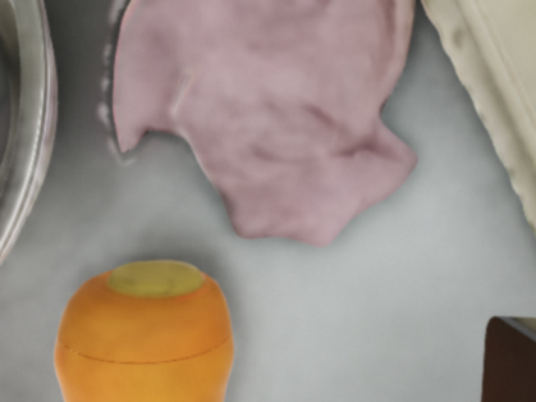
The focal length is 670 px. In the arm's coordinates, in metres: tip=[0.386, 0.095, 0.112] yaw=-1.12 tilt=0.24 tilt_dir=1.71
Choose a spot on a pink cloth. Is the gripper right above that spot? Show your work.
Pink cloth: pixel (321, 14)
Where the gripper would land: (308, 251)
Offset right in the image ≈ 0.006 m
Offset up in the image ≈ 0.097 m
Image right, in the arm's axes = (cos(yaw), sin(yaw)) = (cos(-1.12), sin(-1.12)) = (0.436, -0.900)
Image up, in the arm's axes = (-sin(yaw), cos(yaw)) = (0.900, 0.436)
Move = offset right × image right + offset up × image up = 0.006 × (0.436, -0.900) + 0.097 × (0.900, 0.436) = (0.090, 0.037) m
New position = tip + move = (0.386, 0.095) + (0.090, 0.037) = (0.476, 0.132) m
Distance to move = √(0.090² + 0.037²) = 0.097 m
Lined up (within 0.02 m)? 0.097 ≥ 0.02, so no
